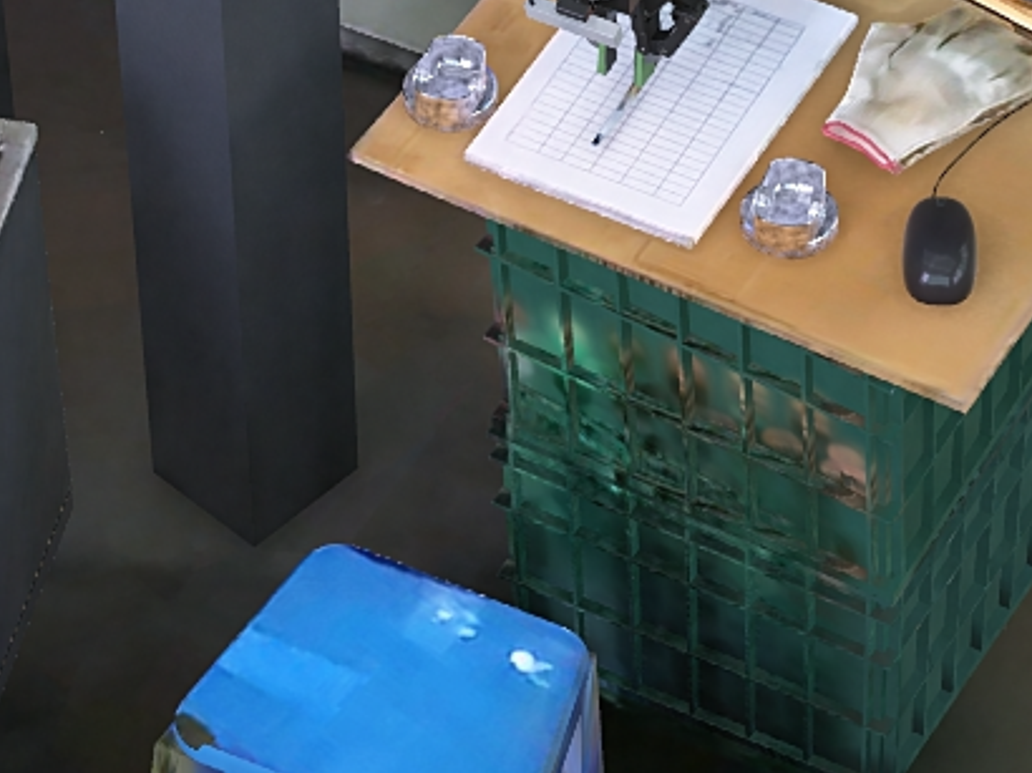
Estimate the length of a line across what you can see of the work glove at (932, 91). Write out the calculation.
Real size ≈ 12.5 cm
Opposite edges: (858, 54), (990, 120)
Size in pixels = √((990 - 858)² + (120 - 54)²) = 148 px
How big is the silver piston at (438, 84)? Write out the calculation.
Real size ≈ 7.9 cm
Opposite edges: (403, 84), (498, 84)
Size in pixels = 498 - 403 = 95 px
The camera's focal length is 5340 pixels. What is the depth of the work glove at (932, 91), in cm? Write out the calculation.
Distance = focal length · real size / size in pixels = 5340 · 12.5 / 148 = 451.0 cm
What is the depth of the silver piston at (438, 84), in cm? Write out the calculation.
Distance = focal length · real size / size in pixels = 5340 · 7.9 / 95 = 444.1 cm
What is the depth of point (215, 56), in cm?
448.8
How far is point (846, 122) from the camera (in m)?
4.40
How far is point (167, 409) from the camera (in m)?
4.89
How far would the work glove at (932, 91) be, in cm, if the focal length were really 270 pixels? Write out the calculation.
Distance = focal length · real size / size in pixels = 270 · 12.5 / 148 = 22.8 cm
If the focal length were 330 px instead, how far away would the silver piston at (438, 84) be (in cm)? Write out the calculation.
Distance = focal length · real size / size in pixels = 330 · 7.9 / 95 = 27.4 cm
